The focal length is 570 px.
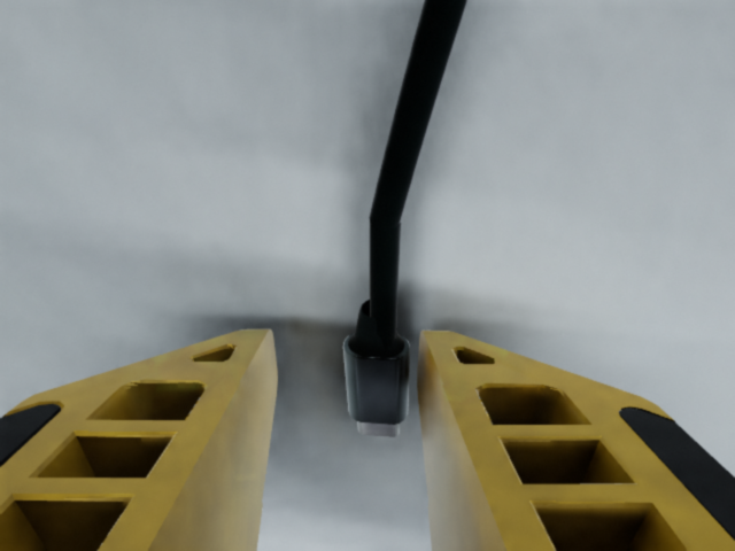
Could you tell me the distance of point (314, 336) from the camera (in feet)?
0.339

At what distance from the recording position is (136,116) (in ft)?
0.260

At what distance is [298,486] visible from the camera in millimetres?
134

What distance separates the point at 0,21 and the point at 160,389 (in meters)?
0.051

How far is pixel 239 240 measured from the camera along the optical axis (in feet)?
0.299

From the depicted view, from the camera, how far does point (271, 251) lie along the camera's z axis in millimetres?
92

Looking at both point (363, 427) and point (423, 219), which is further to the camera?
point (363, 427)

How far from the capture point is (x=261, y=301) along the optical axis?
99 millimetres

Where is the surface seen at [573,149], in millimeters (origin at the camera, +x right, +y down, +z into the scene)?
(28, -17, 78)

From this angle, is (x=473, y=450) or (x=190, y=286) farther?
(x=190, y=286)

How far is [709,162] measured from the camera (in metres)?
0.078

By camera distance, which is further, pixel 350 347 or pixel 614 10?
pixel 350 347

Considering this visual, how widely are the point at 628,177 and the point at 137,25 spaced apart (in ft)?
0.224

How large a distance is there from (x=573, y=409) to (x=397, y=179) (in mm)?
35

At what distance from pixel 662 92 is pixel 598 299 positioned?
0.034 m

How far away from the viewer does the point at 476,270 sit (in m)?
0.092

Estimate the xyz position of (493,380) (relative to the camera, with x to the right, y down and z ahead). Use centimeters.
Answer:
(1.7, 1.4, 7.6)
